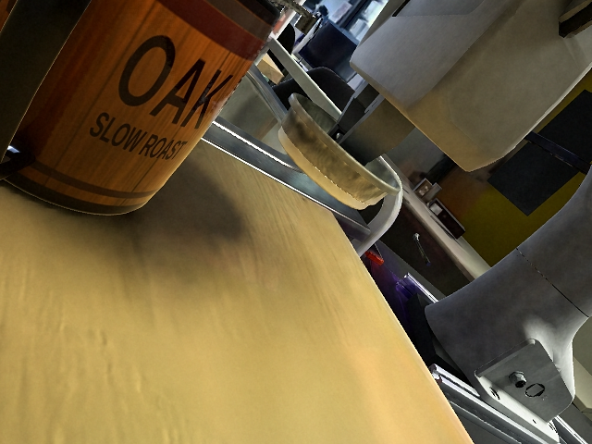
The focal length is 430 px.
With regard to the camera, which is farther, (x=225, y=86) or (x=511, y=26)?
(x=225, y=86)

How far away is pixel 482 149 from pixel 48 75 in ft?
0.470

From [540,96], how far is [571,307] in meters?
0.432

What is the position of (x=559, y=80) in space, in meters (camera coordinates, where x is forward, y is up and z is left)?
(0.132, 0.044, -0.082)

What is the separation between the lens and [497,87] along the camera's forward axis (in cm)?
13.2

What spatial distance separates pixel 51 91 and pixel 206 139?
21.6 cm

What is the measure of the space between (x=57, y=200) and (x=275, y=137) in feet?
1.532

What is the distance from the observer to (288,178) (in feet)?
1.397

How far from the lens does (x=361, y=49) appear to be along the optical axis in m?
0.287

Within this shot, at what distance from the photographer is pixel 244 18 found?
148 mm

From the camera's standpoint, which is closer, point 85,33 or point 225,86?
point 85,33

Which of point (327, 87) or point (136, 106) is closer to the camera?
point (136, 106)

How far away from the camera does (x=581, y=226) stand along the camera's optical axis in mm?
471

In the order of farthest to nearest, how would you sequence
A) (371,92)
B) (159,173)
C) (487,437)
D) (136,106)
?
1. (487,437)
2. (371,92)
3. (159,173)
4. (136,106)

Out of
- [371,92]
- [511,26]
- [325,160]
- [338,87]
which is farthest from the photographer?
[338,87]

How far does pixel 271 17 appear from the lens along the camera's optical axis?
0.160 meters

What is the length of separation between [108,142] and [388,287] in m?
0.538

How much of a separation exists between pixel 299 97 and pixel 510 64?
132 mm

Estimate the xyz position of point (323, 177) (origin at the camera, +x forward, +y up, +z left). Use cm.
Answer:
(21.5, 2.3, -1.4)

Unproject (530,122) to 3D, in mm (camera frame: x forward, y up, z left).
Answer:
(137, 32, -75)

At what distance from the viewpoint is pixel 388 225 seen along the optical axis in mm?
493

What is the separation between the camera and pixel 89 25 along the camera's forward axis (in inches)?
5.20

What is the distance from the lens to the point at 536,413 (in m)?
0.531
